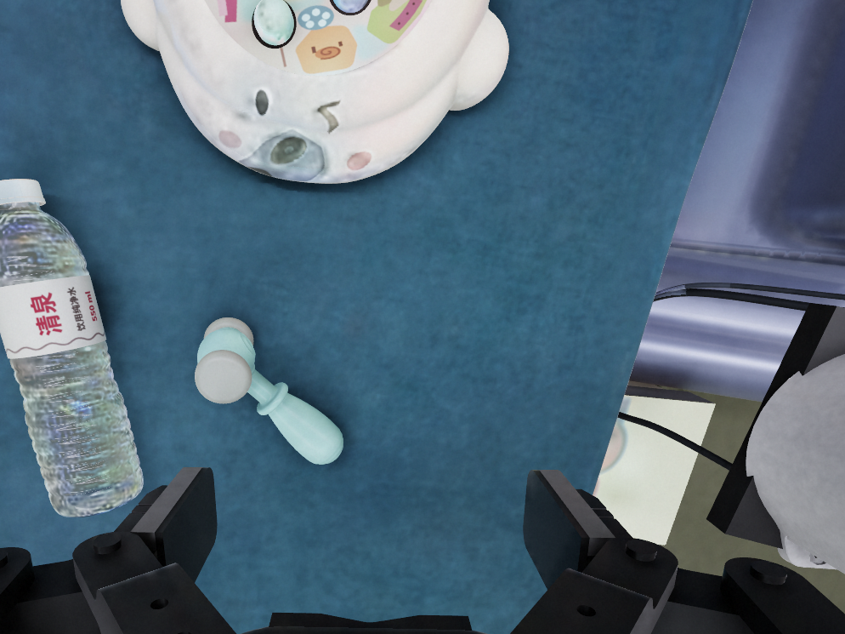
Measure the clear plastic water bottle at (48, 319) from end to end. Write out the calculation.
Actual size ≈ 20.4 cm
Endpoints: (15, 202), (104, 512)
Apparent size = sqrt((104 - 15)^2 + (512 - 202)^2) = 323 px
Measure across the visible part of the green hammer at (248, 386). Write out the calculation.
Actual size ≈ 11.7 cm
Endpoints: (204, 336), (316, 463)
Apparent size = sqrt((316 - 204)^2 + (463 - 336)^2) = 169 px
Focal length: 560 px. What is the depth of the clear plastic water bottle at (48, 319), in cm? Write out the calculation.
Distance from the camera = focal length * actual size / apparent size = 560 * 20.4 / 323 = 35.4 cm
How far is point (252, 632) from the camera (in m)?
0.084
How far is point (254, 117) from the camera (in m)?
0.332
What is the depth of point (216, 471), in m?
0.433
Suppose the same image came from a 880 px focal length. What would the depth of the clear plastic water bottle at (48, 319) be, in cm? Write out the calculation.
Distance from the camera = focal length * actual size / apparent size = 880 * 20.4 / 323 = 55.6 cm
